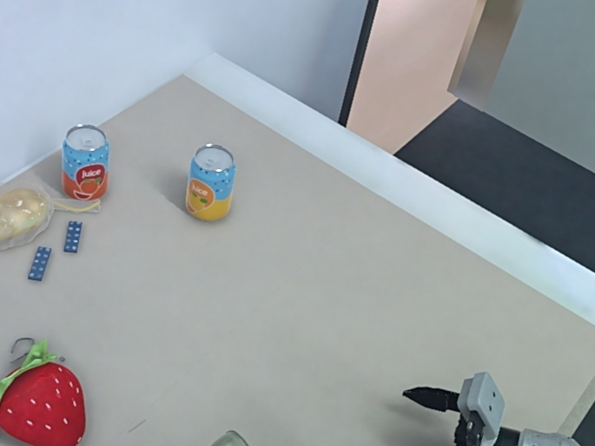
Depth check: is pixel 272,112 in front of the red strawberry plush keychain near 49,411 from the camera's point of view? Format: JSON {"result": false}
Hey, which is nearer the camera, pixel 517,339 or pixel 208,73? Format: JSON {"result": "pixel 517,339"}
Could you figure out which of pixel 342,137 and pixel 441,383 is farther away? Format: JSON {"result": "pixel 342,137"}
